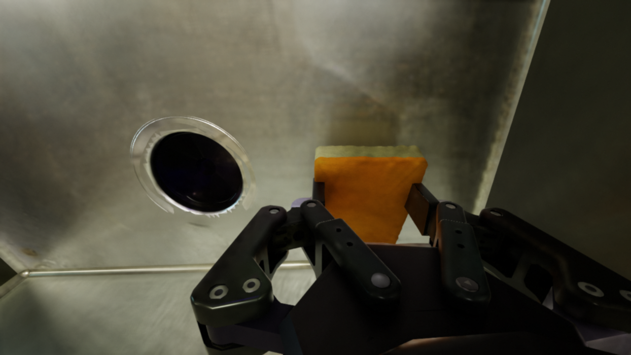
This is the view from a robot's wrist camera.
Query: Checking: how far is the surface at (476, 308) from the surface at (375, 224)?
A. 11.8 cm
B. 6.3 cm
Result: A
Query: Estimate the camera's range to the surface at (214, 333).
A. 7.1 cm
B. 13.6 cm
C. 3.7 cm
Result: A
Query: Tell me the distance from the viewpoint to the surface at (375, 224).
A. 154.9 cm
B. 75.8 cm
C. 18.1 cm
D. 37.1 cm
Result: C
Query: I want to know how far the surface at (176, 334) is from the camera.
A. 14.6 cm
B. 20.7 cm
C. 29.5 cm
Result: B
Query: The surface at (176, 334) is how far from the surface at (161, 328)?
A. 1.9 cm
B. 3.6 cm
Result: A
Query: I'd like to know the distance between the surface at (60, 341) and the surface at (214, 333).
A. 6.8 cm
B. 26.7 cm
C. 13.4 cm
Result: B
Query: How much further from the lens than the surface at (578, 142) is the surface at (60, 341)?
A. 9.0 cm
B. 2.9 cm
C. 6.2 cm
D. 4.2 cm
Result: A
